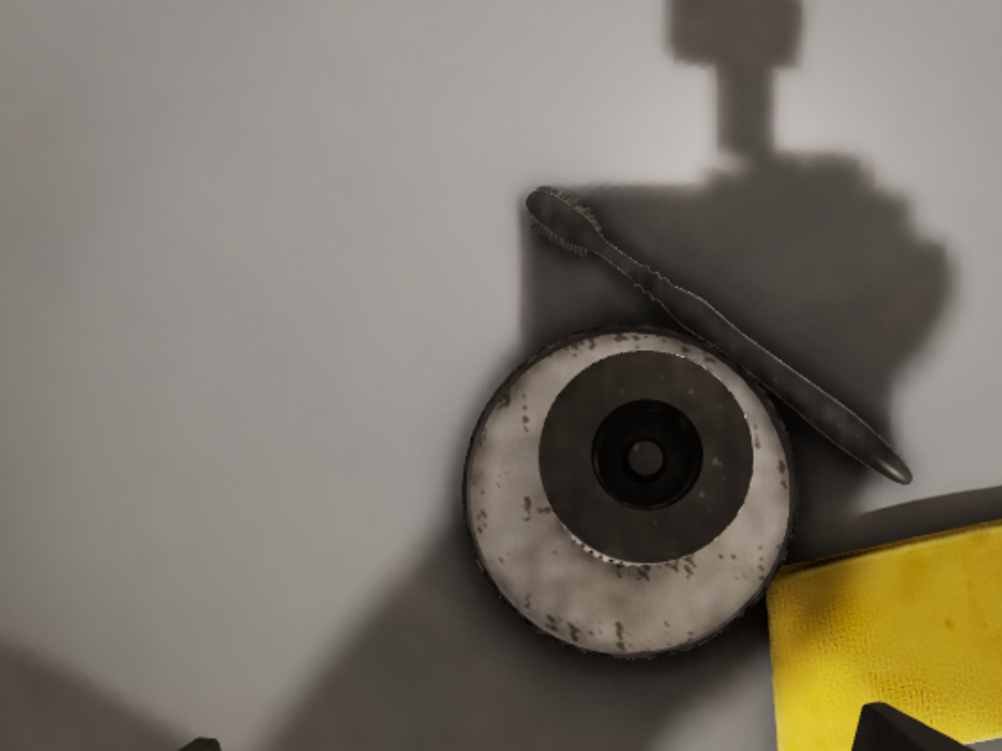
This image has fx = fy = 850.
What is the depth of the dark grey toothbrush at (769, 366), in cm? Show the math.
True span: about 18.1 cm
Endpoints: (527, 195), (901, 459)
Span in pixels = sqrt((901 - 527)^2 + (459 - 195)^2) = 458 px
Depth = focal length * true span / span in pixels = 850 * 18.1 / 458 = 33.6 cm
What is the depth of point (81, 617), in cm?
25.9
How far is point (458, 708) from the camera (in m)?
0.32
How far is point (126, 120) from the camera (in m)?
0.26
